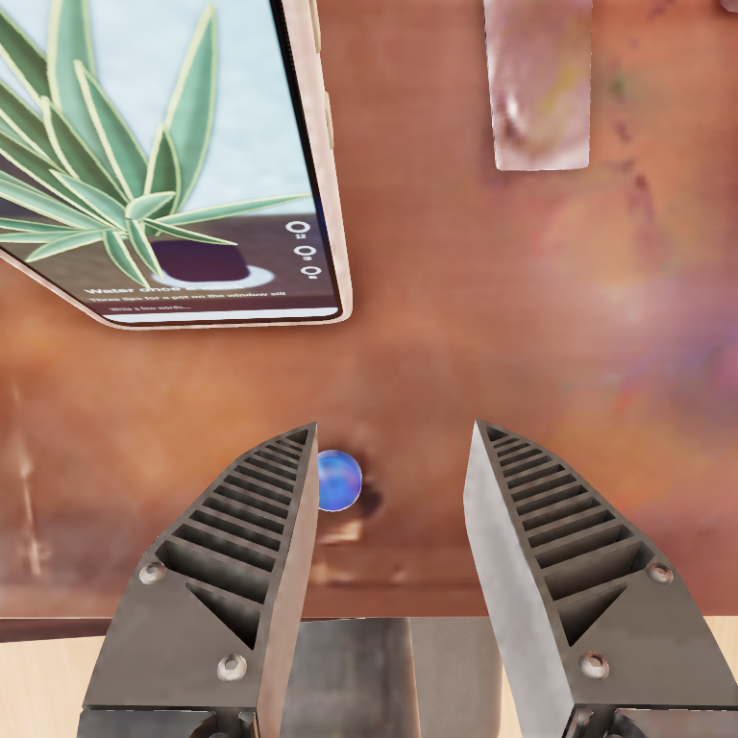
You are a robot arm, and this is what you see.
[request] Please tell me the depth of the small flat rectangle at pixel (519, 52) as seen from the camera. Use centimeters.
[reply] It's 16.9 cm away.
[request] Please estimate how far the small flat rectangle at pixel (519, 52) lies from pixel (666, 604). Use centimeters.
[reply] The distance is about 15.3 cm.
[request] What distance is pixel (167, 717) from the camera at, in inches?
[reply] Approximately 2.8 in.
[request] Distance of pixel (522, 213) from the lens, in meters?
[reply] Pixel (522, 213) sits about 0.182 m away.
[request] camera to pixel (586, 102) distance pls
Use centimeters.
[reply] Its depth is about 17.2 cm.
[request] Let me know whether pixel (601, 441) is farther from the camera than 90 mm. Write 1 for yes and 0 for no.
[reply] 1
